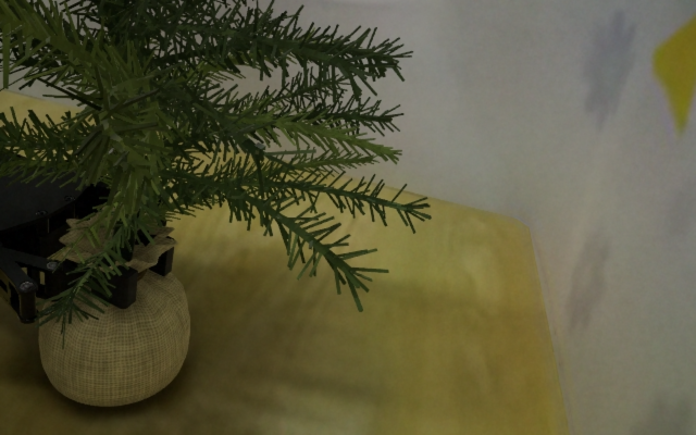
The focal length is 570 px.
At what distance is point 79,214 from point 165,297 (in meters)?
0.070

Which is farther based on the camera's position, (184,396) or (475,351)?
(475,351)

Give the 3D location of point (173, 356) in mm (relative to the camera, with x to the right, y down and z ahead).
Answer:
(-85, 67, 275)

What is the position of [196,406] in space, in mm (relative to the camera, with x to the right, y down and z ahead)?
(-76, 94, 283)

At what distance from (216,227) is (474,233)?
21.3 cm

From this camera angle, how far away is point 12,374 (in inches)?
10.98

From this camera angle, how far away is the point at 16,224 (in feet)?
0.804

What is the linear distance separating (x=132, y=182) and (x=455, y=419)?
251mm

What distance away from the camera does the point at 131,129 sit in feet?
0.369

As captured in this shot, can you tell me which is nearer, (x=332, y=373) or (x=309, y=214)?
(x=332, y=373)

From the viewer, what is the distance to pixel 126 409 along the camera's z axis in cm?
27.4

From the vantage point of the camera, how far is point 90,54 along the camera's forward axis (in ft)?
0.448

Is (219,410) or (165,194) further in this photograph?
(219,410)

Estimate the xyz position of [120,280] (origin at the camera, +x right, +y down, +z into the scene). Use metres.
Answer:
(-0.097, 0.027, 0.241)

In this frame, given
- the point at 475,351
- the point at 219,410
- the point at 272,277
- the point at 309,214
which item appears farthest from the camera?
the point at 309,214

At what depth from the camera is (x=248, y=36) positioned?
0.173 metres

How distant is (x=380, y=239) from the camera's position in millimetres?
443

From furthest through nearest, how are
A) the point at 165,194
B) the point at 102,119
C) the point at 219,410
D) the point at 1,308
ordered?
1. the point at 1,308
2. the point at 219,410
3. the point at 165,194
4. the point at 102,119

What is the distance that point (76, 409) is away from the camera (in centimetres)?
26.9

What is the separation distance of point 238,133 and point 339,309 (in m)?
0.226

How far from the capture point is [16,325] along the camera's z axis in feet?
1.001

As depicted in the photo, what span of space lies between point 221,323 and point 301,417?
0.259 feet

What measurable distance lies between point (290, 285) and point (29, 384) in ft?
0.519
